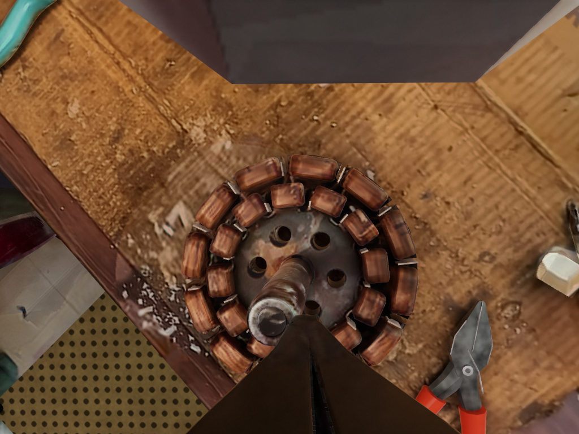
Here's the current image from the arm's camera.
The real-world distance between the small cream block at <558, 270> and point <368, 427> is approximately 225 mm.
The depth of the copper wound motor stator at <364, 304> is 187 mm.
Looking through the camera, the orange handled wire cutters at <466, 346> is about 224 mm away.
